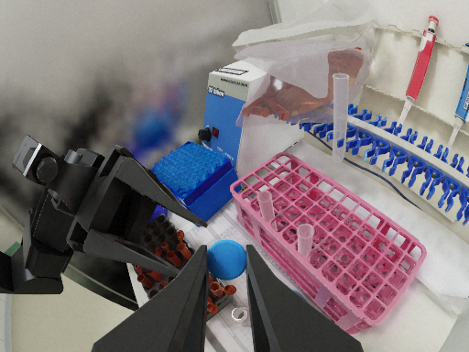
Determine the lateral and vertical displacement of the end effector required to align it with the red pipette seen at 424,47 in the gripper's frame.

Right 28.4 centimetres, up 17.2 centimetres.

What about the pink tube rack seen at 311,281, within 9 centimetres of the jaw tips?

Nope.

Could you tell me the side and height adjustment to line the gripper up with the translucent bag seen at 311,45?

Right 10.3 centimetres, up 13.2 centimetres.

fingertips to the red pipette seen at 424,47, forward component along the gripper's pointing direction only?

Roughly 15.6 centimetres.

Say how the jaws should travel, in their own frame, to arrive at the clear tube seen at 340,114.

Right 11.6 centimetres, up 5.5 centimetres, forward 12.0 centimetres.

